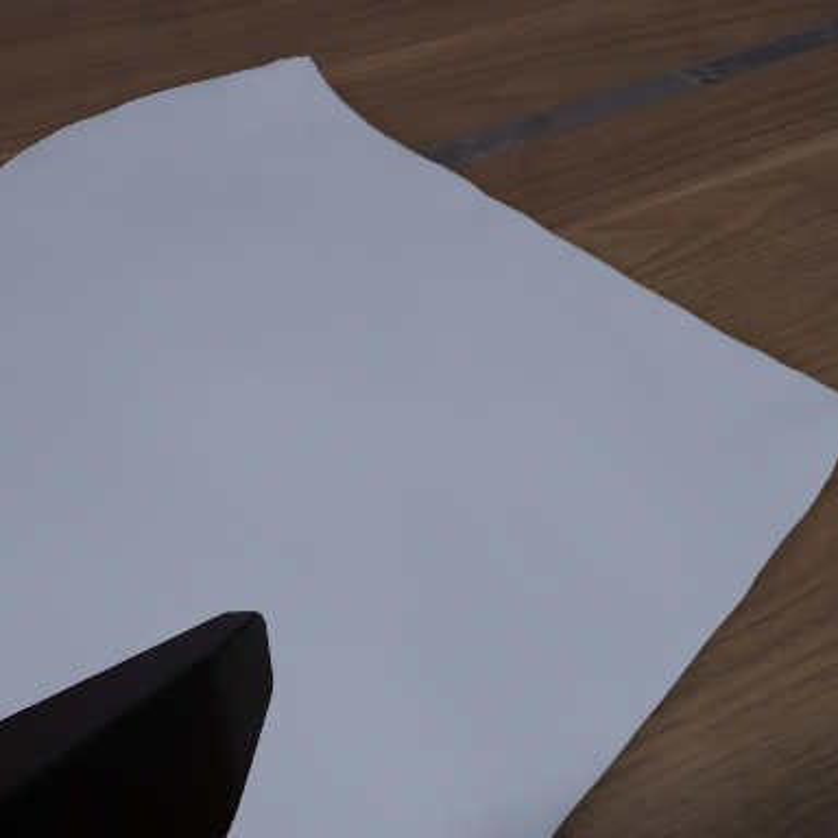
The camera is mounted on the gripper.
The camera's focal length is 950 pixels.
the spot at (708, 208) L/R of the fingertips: Right.
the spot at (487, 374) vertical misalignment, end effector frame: 4 centimeters down.
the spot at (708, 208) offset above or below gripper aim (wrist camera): 2 centimeters up.
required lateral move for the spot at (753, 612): Right.
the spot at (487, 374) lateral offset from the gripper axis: 4 centimeters to the left.
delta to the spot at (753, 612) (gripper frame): 5 centimeters to the right, 10 centimeters down, 20 centimeters forward.
